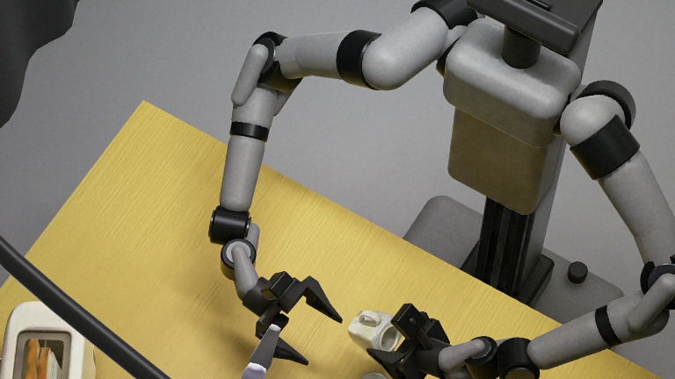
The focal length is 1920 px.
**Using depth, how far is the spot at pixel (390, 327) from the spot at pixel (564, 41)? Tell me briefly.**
Close to 0.62 m.

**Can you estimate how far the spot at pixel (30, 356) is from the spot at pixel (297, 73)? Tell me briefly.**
Best guess: 0.63 m.

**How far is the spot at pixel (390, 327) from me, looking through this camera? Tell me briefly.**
Around 3.16 m.

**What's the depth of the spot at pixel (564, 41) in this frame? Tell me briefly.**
Approximately 2.80 m.

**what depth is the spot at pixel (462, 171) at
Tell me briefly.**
Maybe 3.26 m.

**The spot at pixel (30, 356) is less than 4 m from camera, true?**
yes

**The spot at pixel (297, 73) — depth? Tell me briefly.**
Depth: 3.11 m.

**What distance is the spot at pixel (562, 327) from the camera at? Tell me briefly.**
Close to 2.95 m.

